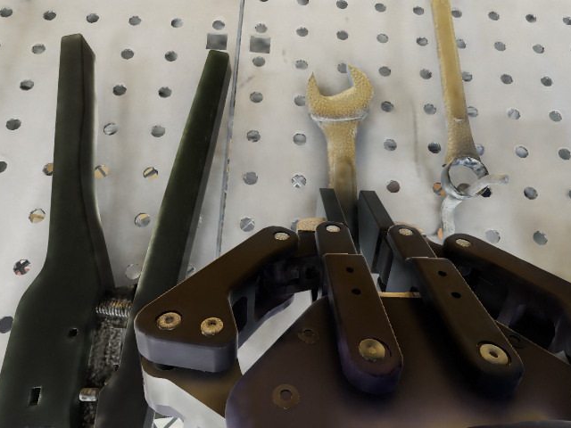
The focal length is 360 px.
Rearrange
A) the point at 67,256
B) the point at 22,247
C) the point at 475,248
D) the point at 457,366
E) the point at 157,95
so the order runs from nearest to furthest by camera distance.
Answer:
the point at 457,366
the point at 475,248
the point at 67,256
the point at 22,247
the point at 157,95

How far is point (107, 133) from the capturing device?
444 millimetres

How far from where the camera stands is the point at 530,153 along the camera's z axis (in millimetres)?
201

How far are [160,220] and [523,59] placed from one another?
237 millimetres

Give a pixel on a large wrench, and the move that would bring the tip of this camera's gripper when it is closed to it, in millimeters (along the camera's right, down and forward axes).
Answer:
(338, 135), offset (-1, -37, 11)

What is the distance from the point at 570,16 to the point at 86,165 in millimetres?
309

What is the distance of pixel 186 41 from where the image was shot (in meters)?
0.215

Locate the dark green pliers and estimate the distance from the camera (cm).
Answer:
(54,357), 13.2 cm

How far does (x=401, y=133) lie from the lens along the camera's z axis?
20.2 cm

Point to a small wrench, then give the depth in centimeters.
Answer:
(459, 133), 17.0 centimeters

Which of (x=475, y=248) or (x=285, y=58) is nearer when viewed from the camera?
(x=475, y=248)

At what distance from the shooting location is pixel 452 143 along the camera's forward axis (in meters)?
0.169

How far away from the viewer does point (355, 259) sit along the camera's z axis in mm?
100

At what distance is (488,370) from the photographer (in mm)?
70

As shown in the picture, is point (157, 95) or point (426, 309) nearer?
point (426, 309)

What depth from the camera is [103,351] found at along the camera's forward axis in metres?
0.139

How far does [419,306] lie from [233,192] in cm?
11.4

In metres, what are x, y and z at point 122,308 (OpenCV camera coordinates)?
(-0.063, 0.037, 0.140)

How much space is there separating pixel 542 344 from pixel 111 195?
187 mm

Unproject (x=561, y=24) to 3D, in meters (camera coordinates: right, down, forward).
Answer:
(0.183, -0.125, 0.234)
